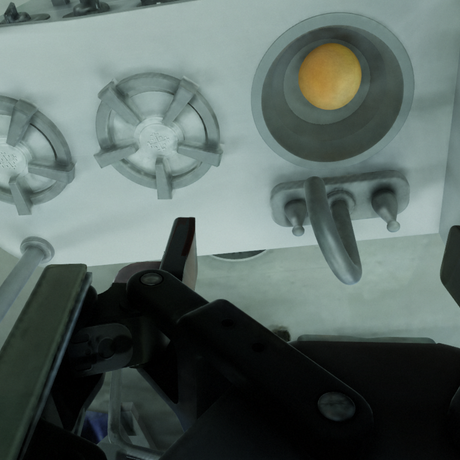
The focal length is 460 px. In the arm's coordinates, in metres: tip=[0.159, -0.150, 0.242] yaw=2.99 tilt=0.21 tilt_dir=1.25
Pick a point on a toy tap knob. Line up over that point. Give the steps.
Toy tap knob: pixel (384, 198)
Where the gripper would land: (285, 19)
Error right in the image ≈ 0.120 m
Error up in the image ≈ -0.172 m
Image right, in the arm's axes = (cos(yaw), sin(yaw)) = (cos(2.99), sin(2.99)) = (-0.989, 0.151)
Image up, in the arm's axes = (-sin(yaw), cos(yaw)) = (-0.151, -0.989)
Move = error right · image right + error up · image up = 0.120 · (-0.989, 0.151) + (-0.172) · (-0.151, -0.989) = (-0.093, 0.188) m
New position = tip + move = (0.159, -0.150) + (-0.093, 0.188) = (0.066, 0.038) m
Distance to move = √((-0.093)² + 0.188²) = 0.210 m
Lined up to begin with (within 0.02 m)? 0.210 ≥ 0.02, so no
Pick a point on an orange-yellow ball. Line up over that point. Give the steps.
Orange-yellow ball: pixel (323, 73)
Where the gripper would land: (285, 19)
Error right in the image ≈ 0.041 m
Error up in the image ≈ -0.047 m
Image right, in the arm's axes = (cos(yaw), sin(yaw)) = (cos(2.99), sin(2.99)) = (-0.989, 0.151)
Image up, in the arm's axes = (-sin(yaw), cos(yaw)) = (-0.151, -0.989)
Move = error right · image right + error up · image up = 0.041 · (-0.989, 0.151) + (-0.047) · (-0.151, -0.989) = (-0.033, 0.053) m
New position = tip + move = (0.159, -0.150) + (-0.033, 0.053) = (0.126, -0.097) m
Distance to move = √((-0.033)² + 0.053²) = 0.062 m
Lined up to begin with (within 0.02 m)? 0.062 ≥ 0.02, so no
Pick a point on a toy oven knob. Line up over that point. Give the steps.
Toy oven knob: pixel (95, 7)
Where the gripper would land: (285, 19)
Error right in the image ≈ -0.187 m
Error up in the image ≈ -0.004 m
Image right, in the arm's axes = (cos(yaw), sin(yaw)) = (cos(2.99), sin(2.99)) = (-0.989, 0.151)
Image up, in the arm's axes = (-sin(yaw), cos(yaw)) = (-0.151, -0.989)
Move = error right · image right + error up · image up = -0.187 · (-0.989, 0.151) + (-0.004) · (-0.151, -0.989) = (0.186, -0.024) m
New position = tip + move = (0.159, -0.150) + (0.186, -0.024) = (0.345, -0.174) m
Distance to move = √(0.186² + (-0.024)²) = 0.188 m
Lined up to begin with (within 0.02 m)? 0.188 ≥ 0.02, so no
